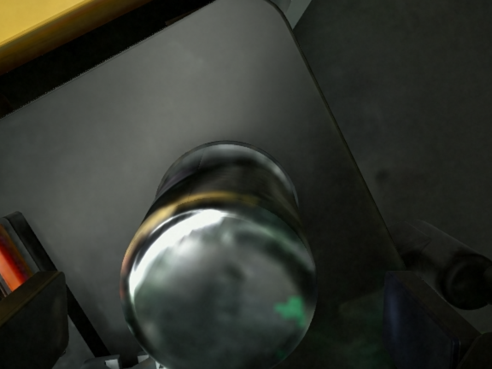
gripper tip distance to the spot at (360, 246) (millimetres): 91
